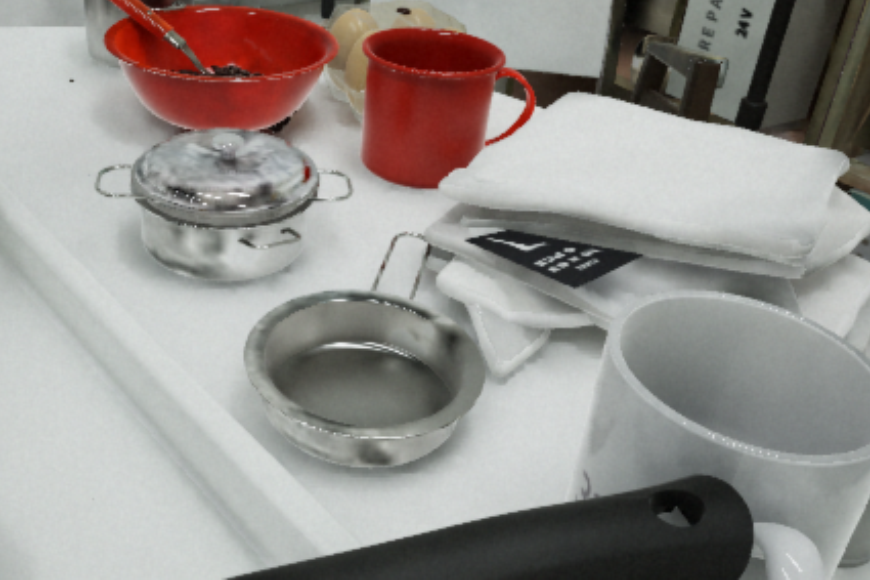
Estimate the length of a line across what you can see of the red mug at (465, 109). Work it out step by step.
Real size ≈ 11.3 cm
Edge pixels: (364, 107), (533, 111)
Size in the image = sqrt((533 - 364)^2 + (111 - 107)^2) = 169 px
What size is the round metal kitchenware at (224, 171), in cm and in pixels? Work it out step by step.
Real size ≈ 9.6 cm
Edge pixels: (135, 171), (317, 171)
Size in the image = 317 - 135 = 182 px
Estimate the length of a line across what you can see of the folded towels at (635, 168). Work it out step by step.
Real size ≈ 16.5 cm
Edge pixels: (495, 142), (826, 205)
Size in the image = sqrt((826 - 495)^2 + (205 - 142)^2) = 337 px
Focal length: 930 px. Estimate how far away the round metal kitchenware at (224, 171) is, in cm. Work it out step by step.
Depth = focal length * real size / size in the image = 930 * 9.6 / 182 = 49.1 cm
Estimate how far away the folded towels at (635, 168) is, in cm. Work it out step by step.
Depth = focal length * real size / size in the image = 930 * 16.5 / 337 = 45.5 cm
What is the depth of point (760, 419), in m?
0.319
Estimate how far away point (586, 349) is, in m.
0.447
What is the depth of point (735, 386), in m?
0.321
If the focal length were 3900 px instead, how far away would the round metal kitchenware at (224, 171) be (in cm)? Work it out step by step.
Depth = focal length * real size / size in the image = 3900 * 9.6 / 182 = 205.7 cm
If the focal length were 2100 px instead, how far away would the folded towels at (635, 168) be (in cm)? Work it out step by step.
Depth = focal length * real size / size in the image = 2100 * 16.5 / 337 = 102.8 cm
